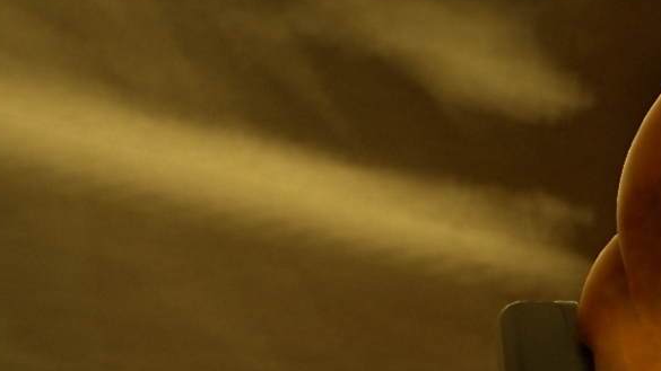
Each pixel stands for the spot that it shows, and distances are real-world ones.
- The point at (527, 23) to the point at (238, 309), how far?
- Just about 0.080 meters.
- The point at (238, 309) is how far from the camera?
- Looks like 0.218 meters.
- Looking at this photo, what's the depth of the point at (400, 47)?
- Around 0.155 meters.
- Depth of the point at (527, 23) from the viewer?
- Roughly 0.149 meters from the viewpoint.
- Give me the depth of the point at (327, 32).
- About 0.153 meters from the camera.
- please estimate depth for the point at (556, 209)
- The point at (556, 209) sits about 0.186 meters away.
